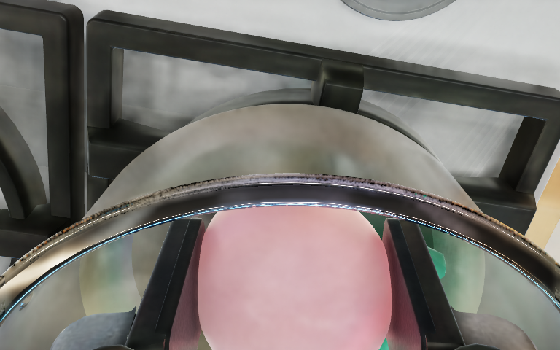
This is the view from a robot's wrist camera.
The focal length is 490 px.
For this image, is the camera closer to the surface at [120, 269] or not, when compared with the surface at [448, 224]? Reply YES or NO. NO.
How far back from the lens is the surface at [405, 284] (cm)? 8.7 cm.
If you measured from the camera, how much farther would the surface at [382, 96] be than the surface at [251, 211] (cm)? 4.9 cm.
